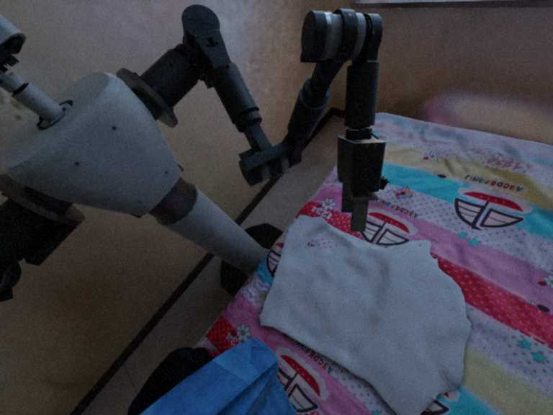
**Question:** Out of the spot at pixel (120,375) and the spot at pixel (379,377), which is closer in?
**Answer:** The spot at pixel (379,377).

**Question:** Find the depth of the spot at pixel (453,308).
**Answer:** About 67.6 centimetres.

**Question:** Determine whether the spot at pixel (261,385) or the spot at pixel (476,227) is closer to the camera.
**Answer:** The spot at pixel (261,385).

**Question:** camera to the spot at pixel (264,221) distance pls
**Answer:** About 168.7 centimetres.

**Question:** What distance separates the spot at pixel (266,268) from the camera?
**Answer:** About 94.2 centimetres.

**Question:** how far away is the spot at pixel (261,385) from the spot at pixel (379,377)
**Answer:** About 45.9 centimetres.

